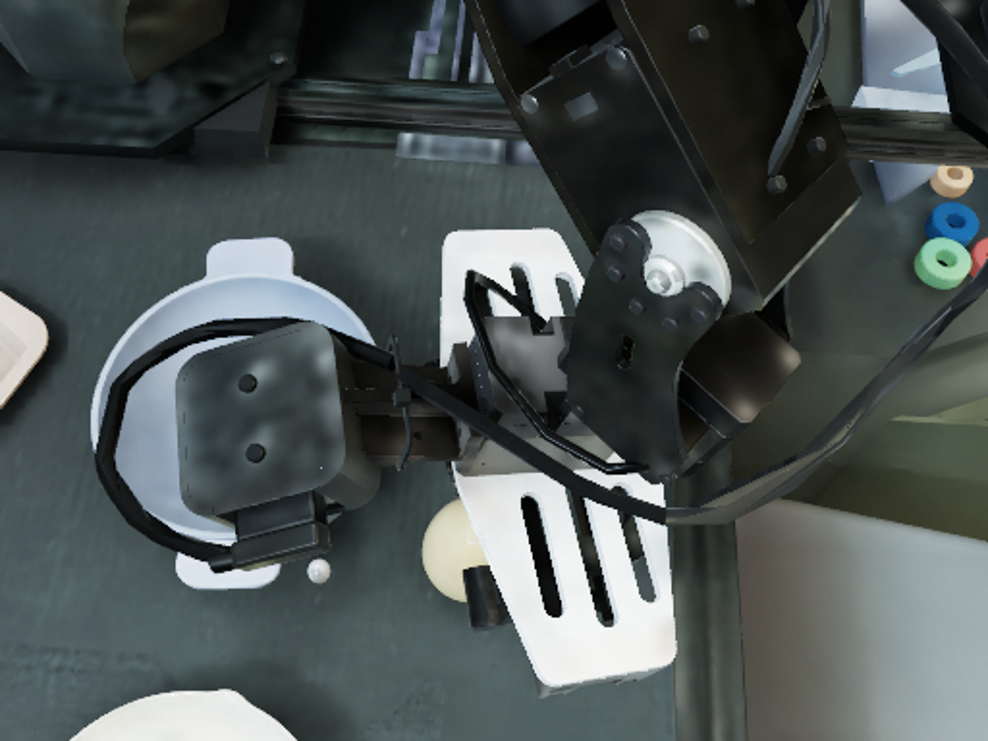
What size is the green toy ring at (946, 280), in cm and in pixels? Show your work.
Actual size ~ 3.9 cm
Edge pixels: (927, 283), (957, 243)
Size in the image = sqrt((957 - 927)**2 + (283 - 243)**2) = 50 px
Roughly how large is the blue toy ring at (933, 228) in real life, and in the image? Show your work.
Actual size ~ 3.8 cm
Edge pixels: (928, 217), (978, 228)
Size in the image = sqrt((978 - 928)**2 + (228 - 217)**2) = 51 px
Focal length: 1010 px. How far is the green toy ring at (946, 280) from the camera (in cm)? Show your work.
Depth = focal length * actual size / size in the image = 1010 * 3.9 / 50 = 78.8 cm
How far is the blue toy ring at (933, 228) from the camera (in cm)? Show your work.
Depth = focal length * actual size / size in the image = 1010 * 3.8 / 51 = 75.3 cm
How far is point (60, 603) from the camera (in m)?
0.427
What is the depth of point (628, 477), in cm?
31.1
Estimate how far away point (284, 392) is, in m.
0.266
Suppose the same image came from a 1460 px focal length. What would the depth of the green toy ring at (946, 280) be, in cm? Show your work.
Depth = focal length * actual size / size in the image = 1460 * 3.9 / 50 = 113.9 cm
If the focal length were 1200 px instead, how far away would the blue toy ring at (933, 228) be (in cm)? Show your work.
Depth = focal length * actual size / size in the image = 1200 * 3.8 / 51 = 89.4 cm
